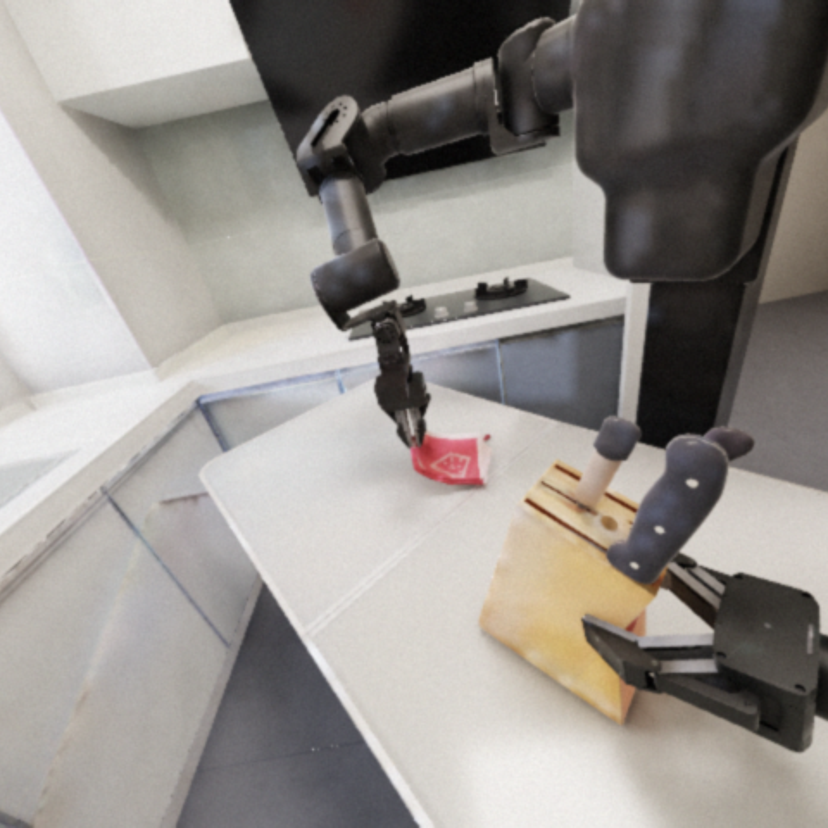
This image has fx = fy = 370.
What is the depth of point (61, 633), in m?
0.666
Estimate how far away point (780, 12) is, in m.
0.347
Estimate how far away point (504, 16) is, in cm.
102.2
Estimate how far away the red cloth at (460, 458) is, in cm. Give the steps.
Real span ~ 14.8 cm
Opposite edges: (410, 455), (489, 460)
Span in the image = sqrt((489 - 410)**2 + (460 - 455)**2) = 79 px
Distance = focal length * real span / span in the image = 370 * 14.8 / 79 = 69.3 cm
